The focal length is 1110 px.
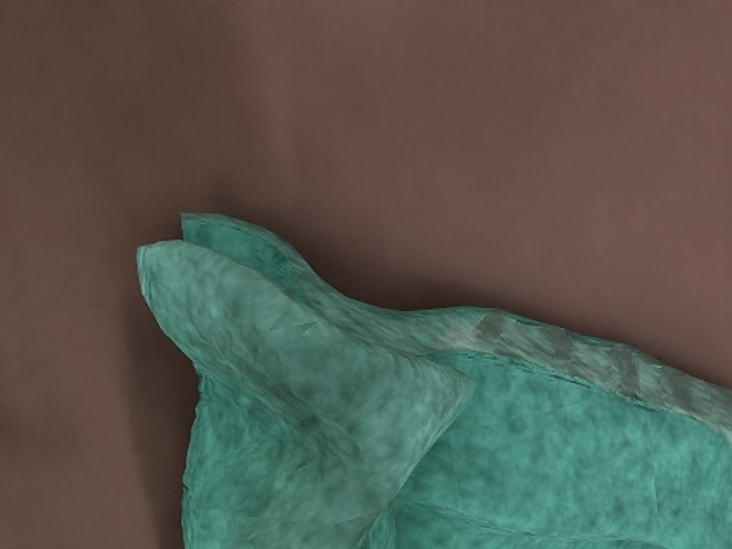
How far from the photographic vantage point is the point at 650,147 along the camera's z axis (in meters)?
0.21

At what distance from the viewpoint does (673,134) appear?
0.21 meters

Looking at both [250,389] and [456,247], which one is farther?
[456,247]

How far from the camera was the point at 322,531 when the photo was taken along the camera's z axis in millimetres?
164

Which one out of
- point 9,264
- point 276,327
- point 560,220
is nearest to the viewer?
point 276,327

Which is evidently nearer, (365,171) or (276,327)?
(276,327)

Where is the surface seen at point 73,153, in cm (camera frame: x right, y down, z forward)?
(-4.8, -2.0, 18.2)

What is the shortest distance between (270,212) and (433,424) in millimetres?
50

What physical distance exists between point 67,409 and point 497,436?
7.5 cm

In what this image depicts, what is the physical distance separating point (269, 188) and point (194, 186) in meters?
0.01

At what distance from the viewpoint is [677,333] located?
0.22 metres

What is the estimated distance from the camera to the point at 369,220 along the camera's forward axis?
197 mm

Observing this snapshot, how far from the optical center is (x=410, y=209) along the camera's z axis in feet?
0.65

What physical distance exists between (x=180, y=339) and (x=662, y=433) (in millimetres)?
93

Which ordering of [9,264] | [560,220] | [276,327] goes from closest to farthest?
[276,327], [9,264], [560,220]

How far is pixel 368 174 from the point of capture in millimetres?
195

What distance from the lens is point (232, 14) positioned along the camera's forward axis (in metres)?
0.18

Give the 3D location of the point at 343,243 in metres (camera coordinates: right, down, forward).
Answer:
(-0.004, -0.006, 0.197)

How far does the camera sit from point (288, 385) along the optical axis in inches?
5.96

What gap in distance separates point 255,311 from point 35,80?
60 millimetres

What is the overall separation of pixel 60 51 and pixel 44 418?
0.06 metres

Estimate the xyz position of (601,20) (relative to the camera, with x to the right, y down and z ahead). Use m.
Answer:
(0.042, -0.045, 0.197)
